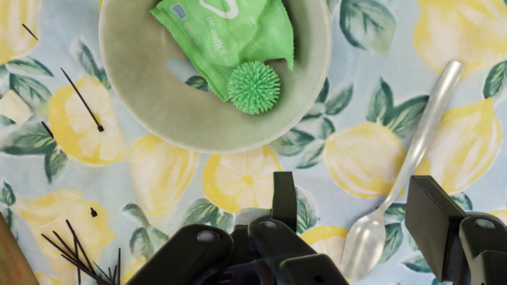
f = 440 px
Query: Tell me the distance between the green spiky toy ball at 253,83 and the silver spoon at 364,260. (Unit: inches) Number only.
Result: 8.0
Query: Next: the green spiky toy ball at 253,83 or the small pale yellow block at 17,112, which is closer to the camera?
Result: green spiky toy ball
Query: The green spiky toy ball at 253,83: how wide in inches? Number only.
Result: 1.5
